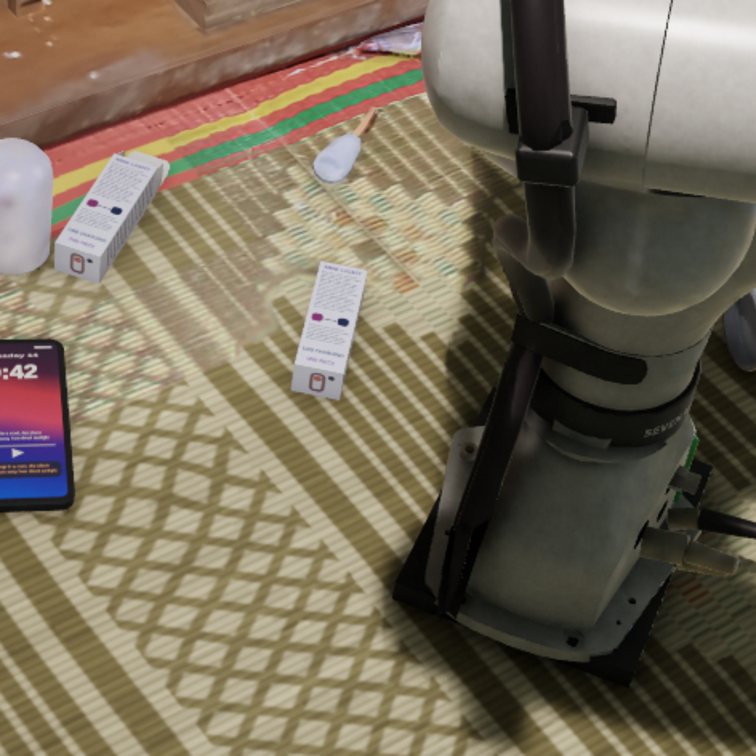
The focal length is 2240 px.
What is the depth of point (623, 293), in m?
1.08
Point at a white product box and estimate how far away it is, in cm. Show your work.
Location: (124, 204)
Opposite edges: (83, 198), (132, 229)
Size in pixels = √((132 - 83)² + (229 - 198)²) = 58 px
Physical size ≈ 4.4 cm
Distance from the camera = focal length × physical size / size in pixels = 2240 × 4.4 / 58 = 169.9 cm
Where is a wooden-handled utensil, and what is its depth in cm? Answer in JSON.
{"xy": [335, 172], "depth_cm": 179.0}
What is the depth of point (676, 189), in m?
1.02
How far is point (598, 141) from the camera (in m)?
0.99
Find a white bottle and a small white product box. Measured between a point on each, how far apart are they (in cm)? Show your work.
White bottle: at (18, 168), depth ≈ 160.5 cm
Small white product box: at (343, 289), depth ≈ 166.6 cm
Offset in the image plane ≈ 24.4 cm
Depth offset = 166.6 - 160.5 = 6.1 cm
Distance = √(offset in the image plane² + depth offset²) = √(24.4² + 6.1²) = 25.2 cm
